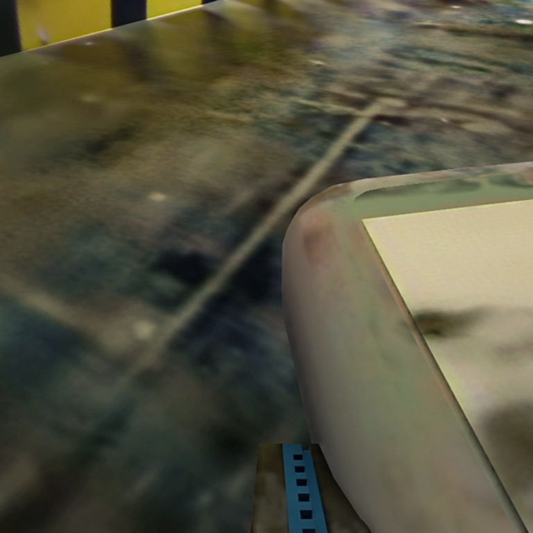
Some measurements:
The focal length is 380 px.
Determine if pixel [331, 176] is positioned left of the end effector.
No
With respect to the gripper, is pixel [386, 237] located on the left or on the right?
Right
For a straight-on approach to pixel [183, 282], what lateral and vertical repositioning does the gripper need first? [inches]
2.3 in to the left; 1.2 in up
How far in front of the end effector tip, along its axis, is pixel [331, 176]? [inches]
10.2 in
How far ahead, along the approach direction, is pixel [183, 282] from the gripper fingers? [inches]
6.2 in
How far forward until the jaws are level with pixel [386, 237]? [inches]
0.5 in
